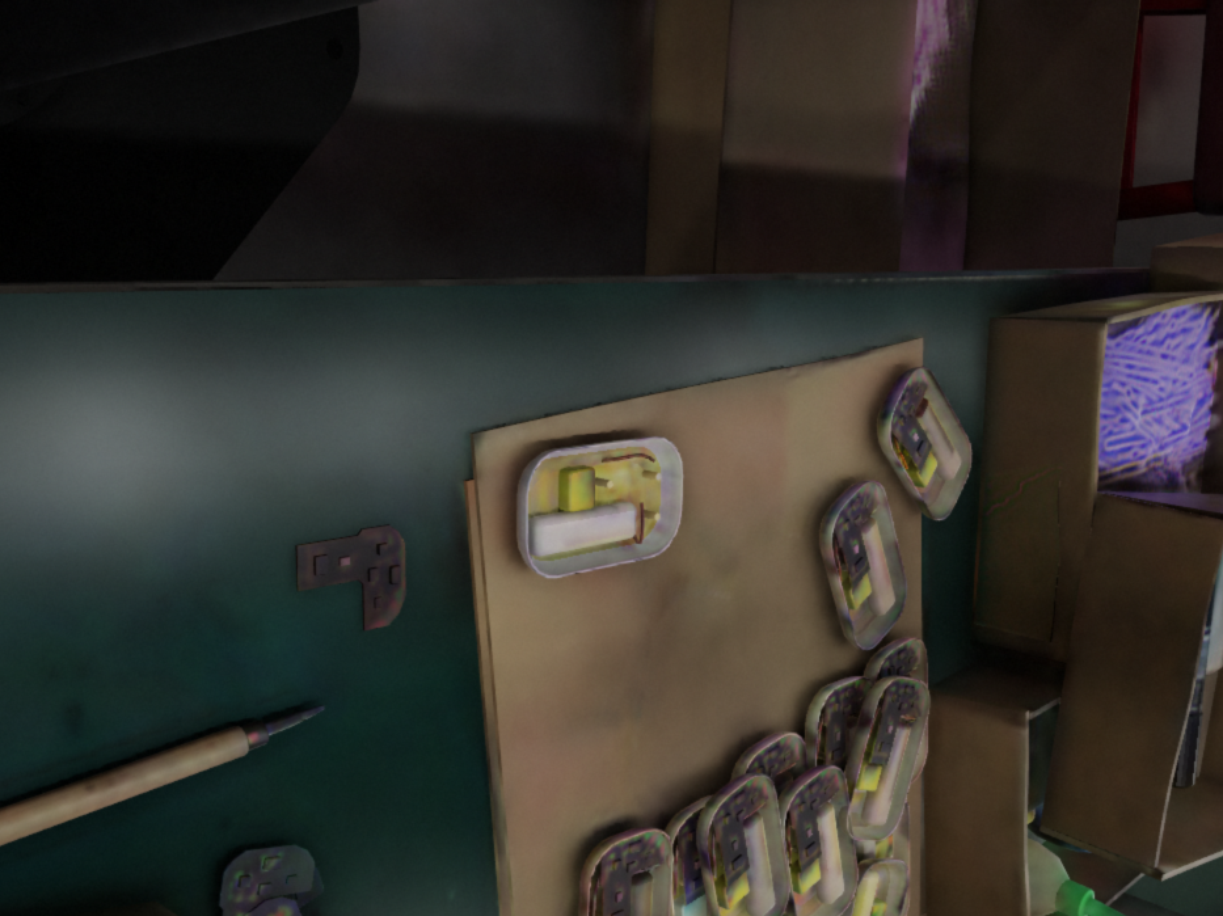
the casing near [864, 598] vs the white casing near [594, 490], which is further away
casing
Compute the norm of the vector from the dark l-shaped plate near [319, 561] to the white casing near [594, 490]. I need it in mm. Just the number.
123
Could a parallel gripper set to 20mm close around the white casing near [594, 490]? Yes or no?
no
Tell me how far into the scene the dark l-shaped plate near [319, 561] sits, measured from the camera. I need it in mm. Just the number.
451
